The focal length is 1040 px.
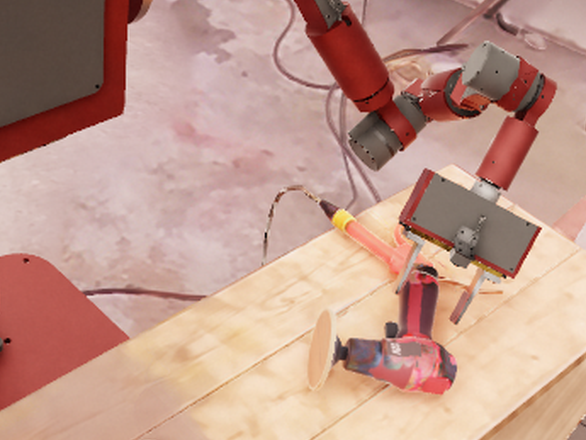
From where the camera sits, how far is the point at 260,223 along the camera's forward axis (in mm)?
2642

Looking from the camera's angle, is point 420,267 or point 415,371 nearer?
point 415,371

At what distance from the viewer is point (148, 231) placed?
255.9 centimetres

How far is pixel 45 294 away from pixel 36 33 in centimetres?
81.7

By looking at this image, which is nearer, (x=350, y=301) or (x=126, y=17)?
(x=126, y=17)

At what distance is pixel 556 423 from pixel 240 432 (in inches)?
21.17

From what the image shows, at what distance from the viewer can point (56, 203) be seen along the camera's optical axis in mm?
2597

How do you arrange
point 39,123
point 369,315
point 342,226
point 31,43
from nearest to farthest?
point 31,43, point 39,123, point 369,315, point 342,226

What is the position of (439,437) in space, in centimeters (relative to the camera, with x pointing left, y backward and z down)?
(-17.2, -121.8, 25.6)

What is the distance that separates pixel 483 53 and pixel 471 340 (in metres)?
0.369

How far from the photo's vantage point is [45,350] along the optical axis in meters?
1.774

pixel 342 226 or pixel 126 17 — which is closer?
pixel 126 17

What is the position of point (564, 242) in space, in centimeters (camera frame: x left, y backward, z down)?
(-40.3, -154.2, 3.3)

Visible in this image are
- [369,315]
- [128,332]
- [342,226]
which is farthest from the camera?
[128,332]

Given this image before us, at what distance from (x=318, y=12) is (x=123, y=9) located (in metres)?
0.307

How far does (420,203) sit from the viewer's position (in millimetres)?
1286

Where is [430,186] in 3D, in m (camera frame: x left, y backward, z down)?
(-0.170, -1.285, -0.042)

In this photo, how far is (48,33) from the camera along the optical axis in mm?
1165

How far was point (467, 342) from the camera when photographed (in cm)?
134.9

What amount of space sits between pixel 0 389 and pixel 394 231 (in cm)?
71.0

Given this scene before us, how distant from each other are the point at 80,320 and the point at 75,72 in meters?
0.717

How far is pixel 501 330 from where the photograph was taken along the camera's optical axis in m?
1.375

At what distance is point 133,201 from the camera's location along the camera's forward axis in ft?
8.667
